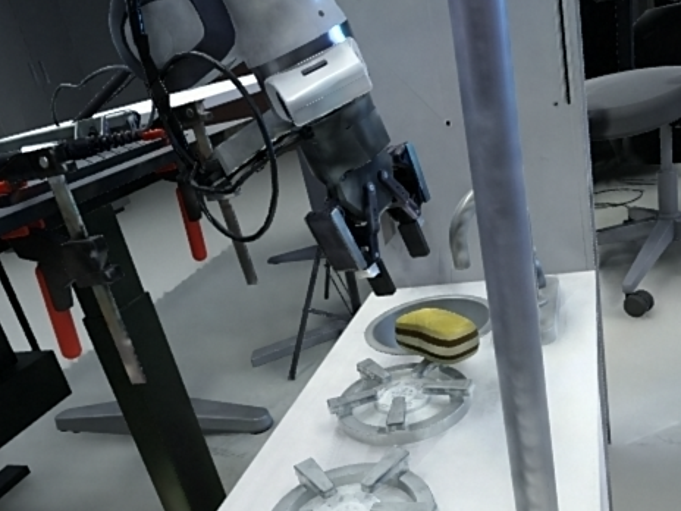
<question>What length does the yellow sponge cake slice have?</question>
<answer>About 8.7 cm.</answer>
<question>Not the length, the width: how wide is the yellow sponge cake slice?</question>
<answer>Best guess: 5.1 cm.</answer>
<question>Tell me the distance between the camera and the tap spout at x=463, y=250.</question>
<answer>68.1 cm.</answer>
